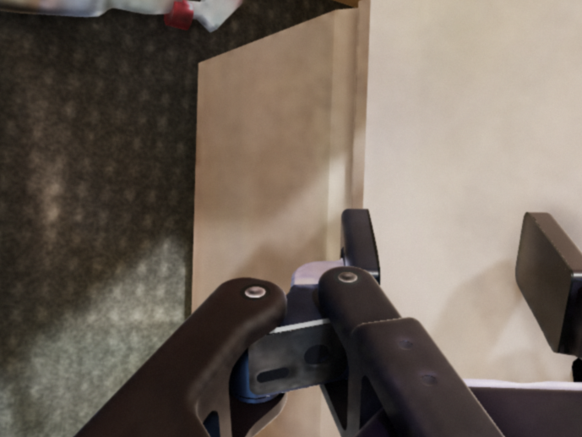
Question: What depth does the camera see the spot at pixel (409, 91) at? (in cm) Round it. Number only.
Answer: 22

Question: What distance separates the spot at pixel (310, 382) from the camera? (in cm) Round it. Number only.
Answer: 13

Question: camera to the spot at pixel (285, 271) distance pls
(in cm) Round it. Number only.
Answer: 51

Question: is the spot at pixel (538, 389) more distant from the lens than the spot at pixel (264, 364)
Answer yes or no.
Answer: No

Question: Which would the camera see as farther away: the spot at pixel (301, 325) or the spot at pixel (22, 264)?
Answer: spot at pixel (22, 264)

Question: Please compute the straight-line distance between the spot at pixel (264, 364) and the spot at pixel (310, 382). (in cm) Round it. Number only.
Answer: 1

Question: Estimate how far the spot at pixel (301, 325) lies from the spot at pixel (285, 271) in the physical scene. (in cm) Round it. Number only.
Answer: 39

